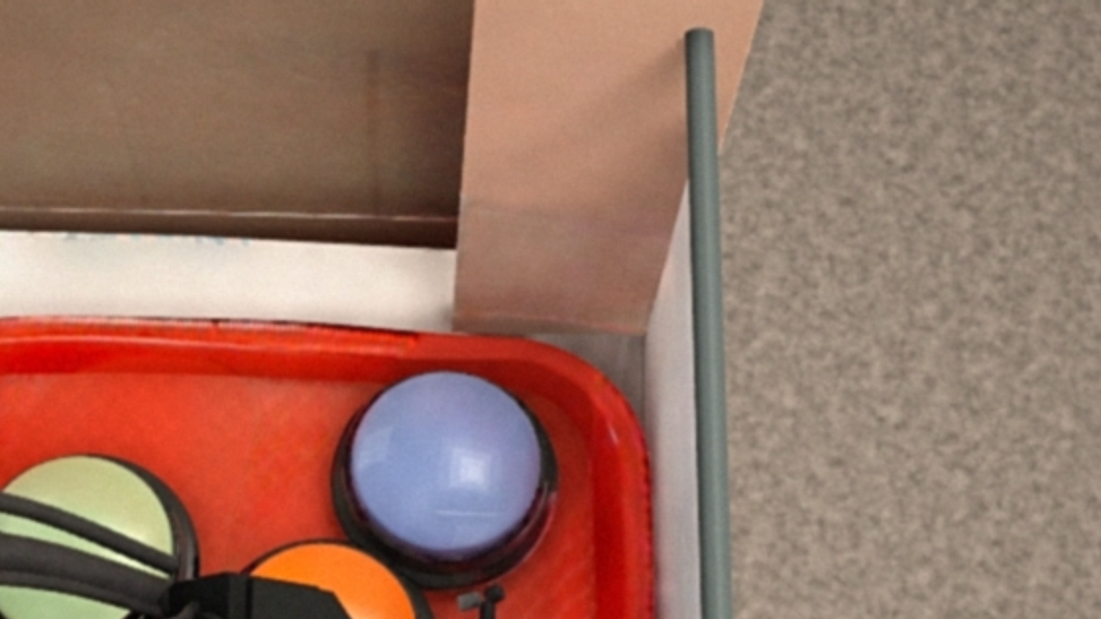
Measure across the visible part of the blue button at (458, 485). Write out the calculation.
Real size ≈ 8.6 cm
Edges: (352, 415), (540, 540)
Apparent size = sqrt((540 - 352)^2 + (540 - 415)^2) = 226 px
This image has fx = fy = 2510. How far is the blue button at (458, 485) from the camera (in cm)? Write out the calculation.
Distance from the camera = focal length * real size / apparent size = 2510 * 8.6 / 226 = 95.5 cm
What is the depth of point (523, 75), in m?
0.778
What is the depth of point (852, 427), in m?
1.782
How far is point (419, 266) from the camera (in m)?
1.008
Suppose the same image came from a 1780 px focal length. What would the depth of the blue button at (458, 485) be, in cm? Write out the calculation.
Distance from the camera = focal length * real size / apparent size = 1780 * 8.6 / 226 = 67.7 cm
